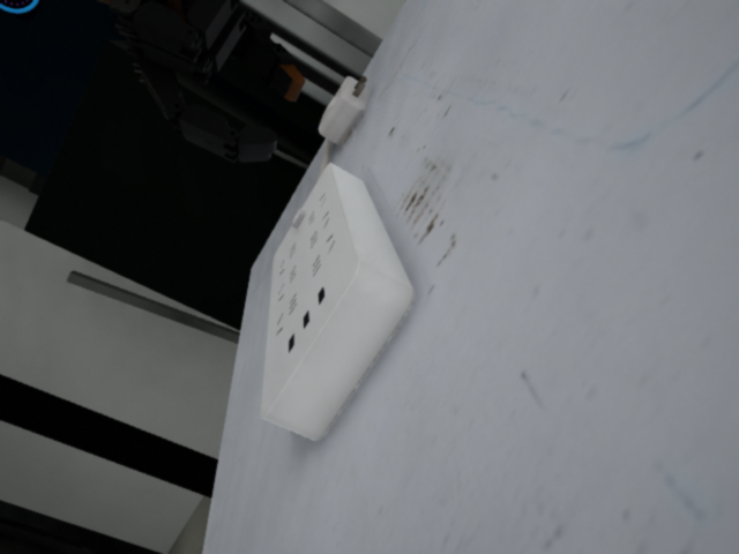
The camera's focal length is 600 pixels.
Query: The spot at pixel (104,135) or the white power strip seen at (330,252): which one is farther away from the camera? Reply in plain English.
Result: Farther: the spot at pixel (104,135)
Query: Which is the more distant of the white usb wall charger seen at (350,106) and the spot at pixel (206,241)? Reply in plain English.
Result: the spot at pixel (206,241)
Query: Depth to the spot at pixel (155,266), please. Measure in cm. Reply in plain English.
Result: The camera is 228 cm from the spot at pixel (155,266).
